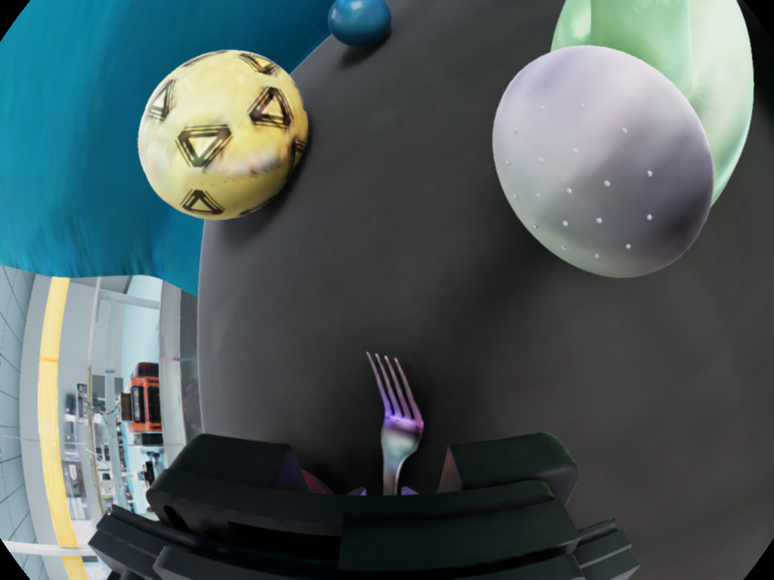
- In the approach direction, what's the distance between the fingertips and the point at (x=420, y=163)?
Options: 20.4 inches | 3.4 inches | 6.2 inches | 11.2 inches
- 3.4 inches
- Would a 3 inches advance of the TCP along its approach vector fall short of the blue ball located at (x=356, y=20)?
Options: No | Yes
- Yes
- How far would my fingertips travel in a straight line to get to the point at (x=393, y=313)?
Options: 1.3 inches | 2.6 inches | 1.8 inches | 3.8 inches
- 3.8 inches
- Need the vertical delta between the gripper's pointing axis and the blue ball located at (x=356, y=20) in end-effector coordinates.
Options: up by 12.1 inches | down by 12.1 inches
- up by 12.1 inches
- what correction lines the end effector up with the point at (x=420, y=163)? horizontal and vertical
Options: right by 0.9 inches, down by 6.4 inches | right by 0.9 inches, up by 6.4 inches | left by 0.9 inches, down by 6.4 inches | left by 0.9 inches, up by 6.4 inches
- right by 0.9 inches, up by 6.4 inches
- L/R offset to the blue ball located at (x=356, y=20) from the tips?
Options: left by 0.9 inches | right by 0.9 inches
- left by 0.9 inches
